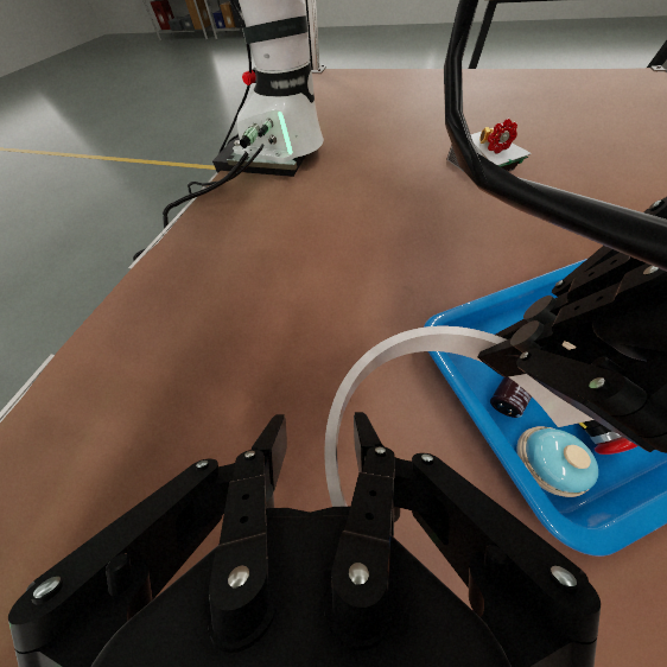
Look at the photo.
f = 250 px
Distance between the point at (274, 273) and the white semicircular bracket @ (417, 338) please
Answer in a sentence.
Answer:
Going straight from the point at (274, 273) to the white semicircular bracket @ (417, 338) covers 0.330 m.
Tell which is farther away: the light blue bell @ (552, 465) or the point at (262, 12). Answer in a sentence.
Answer:
Looking at the light blue bell @ (552, 465) and the point at (262, 12), the one further back is the point at (262, 12).
In this picture, how far from the camera is the white semicircular bracket @ (417, 338)? Answer in a sentence.
Answer:
Measured from the camera, the white semicircular bracket @ (417, 338) is 0.179 m away.
